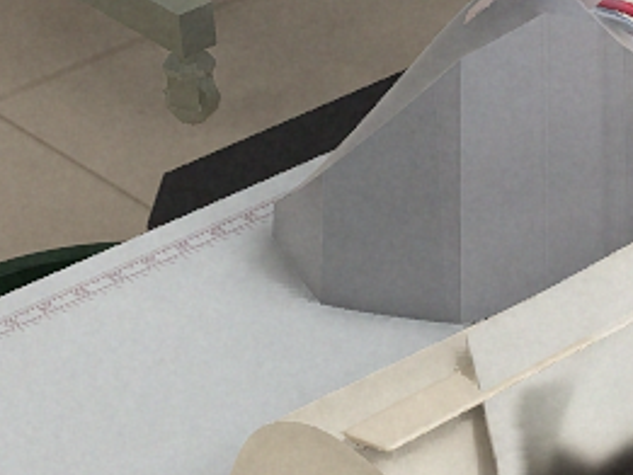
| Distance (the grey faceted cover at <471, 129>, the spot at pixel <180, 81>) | 1.83 m |
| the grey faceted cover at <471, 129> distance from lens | 2.94 m |
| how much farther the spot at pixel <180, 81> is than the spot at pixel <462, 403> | 2.08 m |
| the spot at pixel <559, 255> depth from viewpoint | 2.99 m |
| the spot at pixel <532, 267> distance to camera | 2.98 m |
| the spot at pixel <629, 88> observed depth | 2.97 m |
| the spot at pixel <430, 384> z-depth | 2.71 m |
